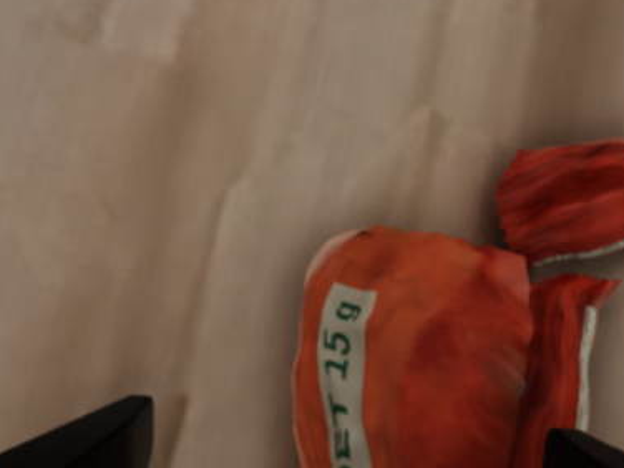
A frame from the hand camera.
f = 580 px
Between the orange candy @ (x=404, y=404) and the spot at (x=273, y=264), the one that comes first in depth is the orange candy @ (x=404, y=404).
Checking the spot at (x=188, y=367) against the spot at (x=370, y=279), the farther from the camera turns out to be the spot at (x=188, y=367).
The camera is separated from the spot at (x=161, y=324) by 0.140 meters.
